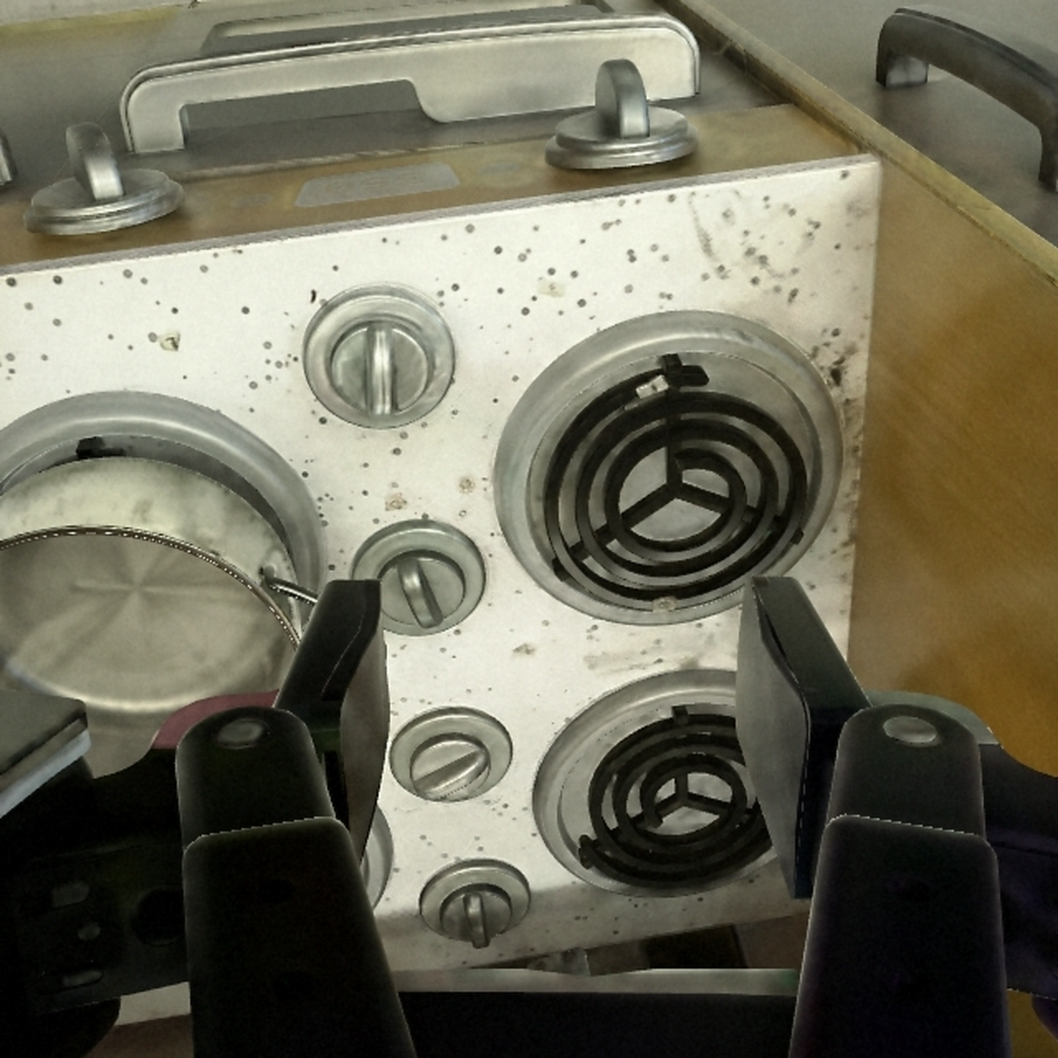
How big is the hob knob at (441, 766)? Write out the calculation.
Real size ≈ 3.5 cm
Edge pixels: (408, 766), (490, 766)
Size in pixels = 490 - 408 = 82 px
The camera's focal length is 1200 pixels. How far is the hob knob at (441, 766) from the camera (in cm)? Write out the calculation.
Depth = focal length · real size / size in pixels = 1200 · 3.5 / 82 = 51.2 cm
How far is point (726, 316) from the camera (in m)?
0.429
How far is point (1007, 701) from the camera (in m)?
0.371
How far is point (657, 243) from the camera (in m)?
0.415
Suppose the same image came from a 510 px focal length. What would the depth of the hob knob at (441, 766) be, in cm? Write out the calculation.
Depth = focal length · real size / size in pixels = 510 · 3.5 / 82 = 21.8 cm
